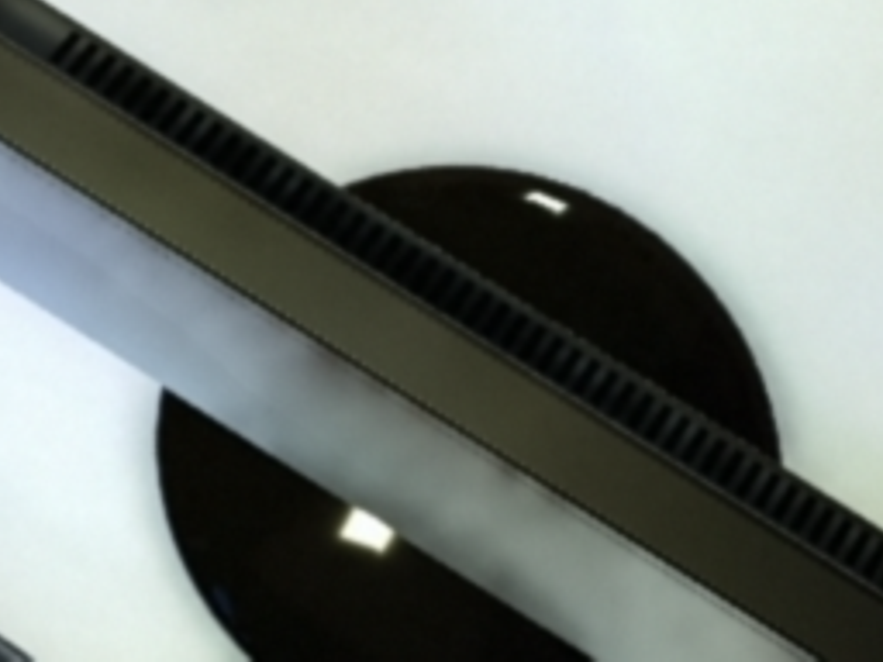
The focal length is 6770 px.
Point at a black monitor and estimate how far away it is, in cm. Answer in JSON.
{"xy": [567, 367], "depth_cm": 188.4}
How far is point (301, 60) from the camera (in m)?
2.263
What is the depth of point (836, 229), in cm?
226.0
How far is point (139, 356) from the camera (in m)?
2.094
